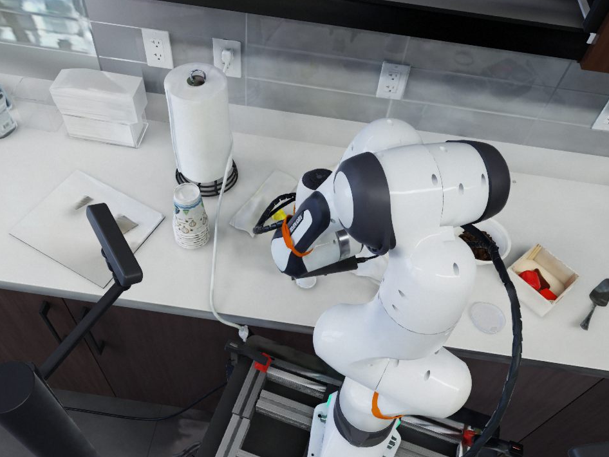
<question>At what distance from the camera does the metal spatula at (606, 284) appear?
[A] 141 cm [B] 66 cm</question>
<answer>[A]</answer>
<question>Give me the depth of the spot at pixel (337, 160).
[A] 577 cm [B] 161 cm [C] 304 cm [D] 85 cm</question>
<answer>[B]</answer>
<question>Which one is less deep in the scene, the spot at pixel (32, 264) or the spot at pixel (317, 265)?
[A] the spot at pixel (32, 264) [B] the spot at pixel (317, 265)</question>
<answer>[B]</answer>
